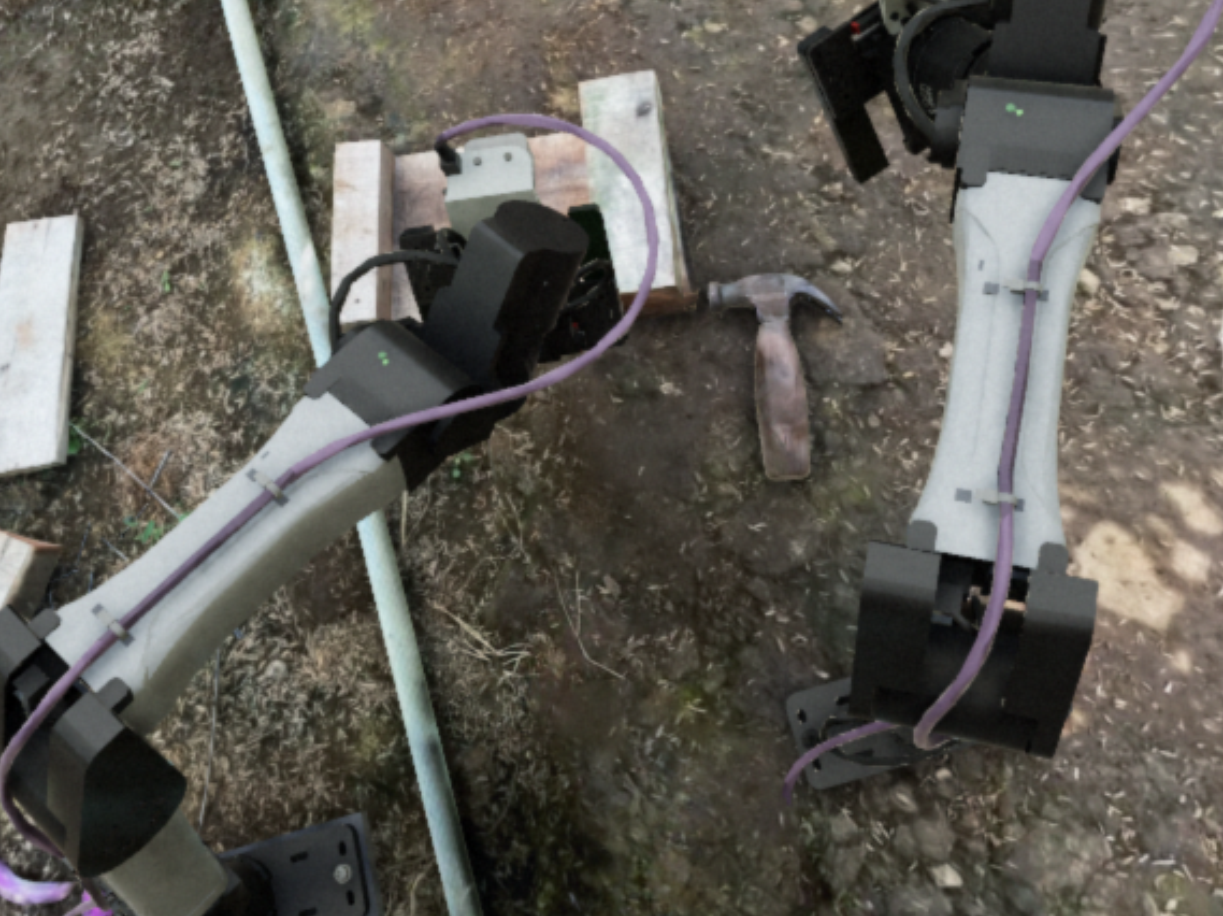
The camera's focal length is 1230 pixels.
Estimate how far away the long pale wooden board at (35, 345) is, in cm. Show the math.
True span ≈ 26.1 cm
Edges: (15, 474), (56, 217)
Span in the image = √((56 - 15)² + (474 - 217)²) = 260 px
Distance from the camera = focal length · true span / span in the image = 1230 · 26.1 / 260 = 123.5 cm
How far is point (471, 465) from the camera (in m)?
1.066
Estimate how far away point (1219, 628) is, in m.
0.915
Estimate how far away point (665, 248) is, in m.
0.971
